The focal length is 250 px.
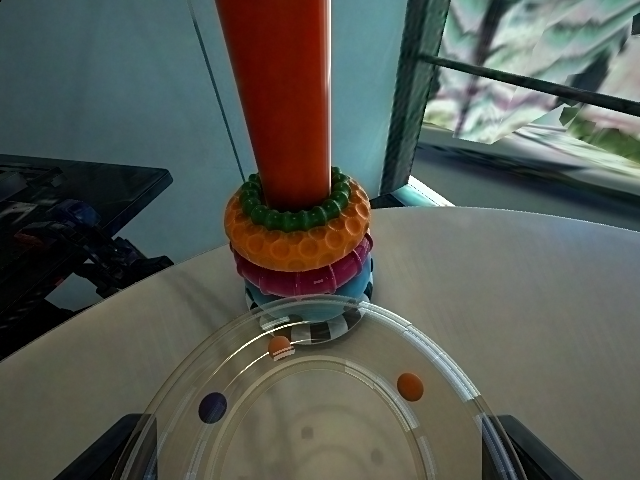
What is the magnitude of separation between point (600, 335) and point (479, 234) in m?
0.12

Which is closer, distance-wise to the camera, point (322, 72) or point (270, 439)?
point (322, 72)

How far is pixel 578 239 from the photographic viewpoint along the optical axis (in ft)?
0.82

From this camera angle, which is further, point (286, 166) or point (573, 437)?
point (573, 437)

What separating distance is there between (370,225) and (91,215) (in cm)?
36.3

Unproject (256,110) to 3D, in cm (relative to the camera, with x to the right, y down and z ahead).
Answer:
(-2.5, -5.1, 10.0)

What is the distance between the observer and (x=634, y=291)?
0.21 metres

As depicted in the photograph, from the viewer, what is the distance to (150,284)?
9.23 inches

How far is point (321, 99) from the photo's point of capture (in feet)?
0.33

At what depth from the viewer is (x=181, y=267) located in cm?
24.7

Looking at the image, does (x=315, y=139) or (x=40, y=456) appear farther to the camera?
(x=40, y=456)

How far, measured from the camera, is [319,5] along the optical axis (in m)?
0.08

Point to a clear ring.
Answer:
(420, 397)

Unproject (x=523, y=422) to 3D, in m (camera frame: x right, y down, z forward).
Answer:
(0.123, 0.111, 0.153)

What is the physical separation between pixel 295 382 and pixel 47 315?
1.632 ft

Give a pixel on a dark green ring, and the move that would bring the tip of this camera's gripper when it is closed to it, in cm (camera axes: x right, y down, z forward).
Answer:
[253, 200], offset (-3.5, -7.4, 5.9)

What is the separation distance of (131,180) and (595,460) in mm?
634

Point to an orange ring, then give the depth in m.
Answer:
(343,228), 0.130 m

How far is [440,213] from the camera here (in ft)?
0.94

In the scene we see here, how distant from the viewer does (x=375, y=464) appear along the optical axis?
14.3cm
